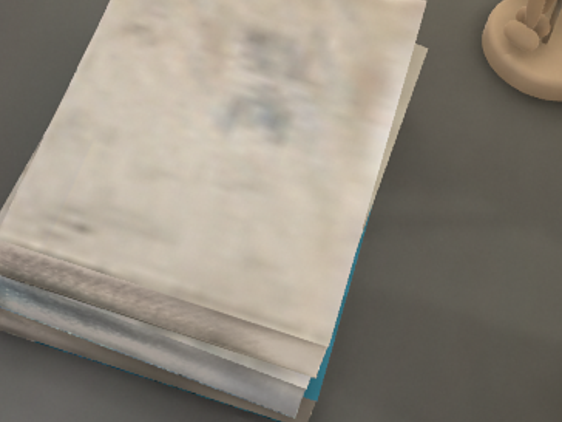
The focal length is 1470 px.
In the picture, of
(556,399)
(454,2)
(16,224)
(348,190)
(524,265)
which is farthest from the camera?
(454,2)

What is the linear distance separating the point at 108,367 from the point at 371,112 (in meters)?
0.180

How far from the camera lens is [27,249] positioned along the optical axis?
2.109ft

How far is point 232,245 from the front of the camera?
2.177 feet

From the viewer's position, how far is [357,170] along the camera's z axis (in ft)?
2.309

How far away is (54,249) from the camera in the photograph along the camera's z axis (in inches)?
25.36

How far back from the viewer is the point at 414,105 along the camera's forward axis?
852 millimetres

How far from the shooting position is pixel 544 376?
75.5cm

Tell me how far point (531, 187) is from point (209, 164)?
226 mm

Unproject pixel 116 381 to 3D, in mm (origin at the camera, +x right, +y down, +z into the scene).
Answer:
(-79, 82, 707)

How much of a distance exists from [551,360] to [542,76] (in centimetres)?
18.8

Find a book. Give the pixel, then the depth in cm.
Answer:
(152, 350), 67.3 cm

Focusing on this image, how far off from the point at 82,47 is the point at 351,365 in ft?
0.802

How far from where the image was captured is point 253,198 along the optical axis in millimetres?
682

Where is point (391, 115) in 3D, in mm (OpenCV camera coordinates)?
(55, -48, 729)

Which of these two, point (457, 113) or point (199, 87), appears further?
point (457, 113)

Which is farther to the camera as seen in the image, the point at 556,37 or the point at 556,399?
the point at 556,37

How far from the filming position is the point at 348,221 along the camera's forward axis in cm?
68.4
